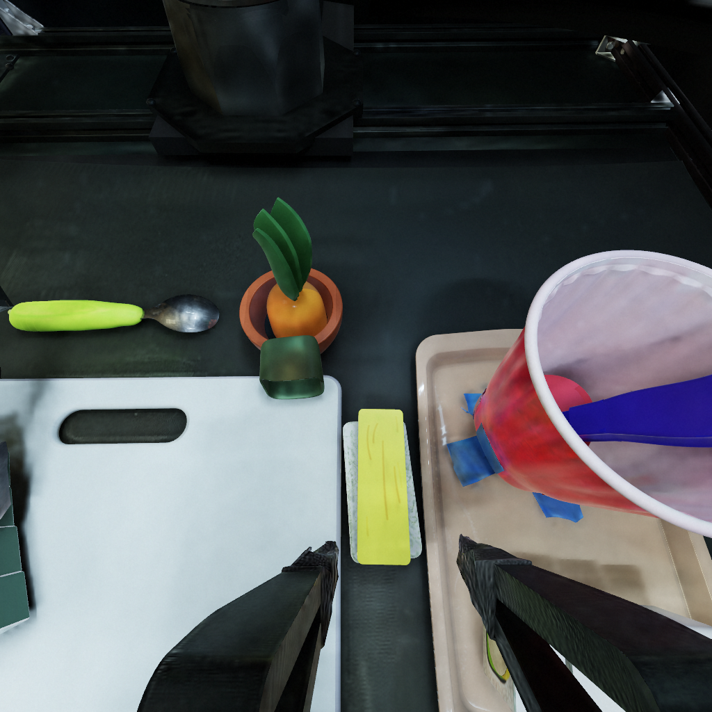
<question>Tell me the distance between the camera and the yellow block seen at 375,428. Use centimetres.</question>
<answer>around 17.7cm</answer>
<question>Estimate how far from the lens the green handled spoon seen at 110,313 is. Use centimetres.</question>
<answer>around 22.7cm</answer>
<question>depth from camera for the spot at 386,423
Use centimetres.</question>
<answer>around 17.9cm</answer>
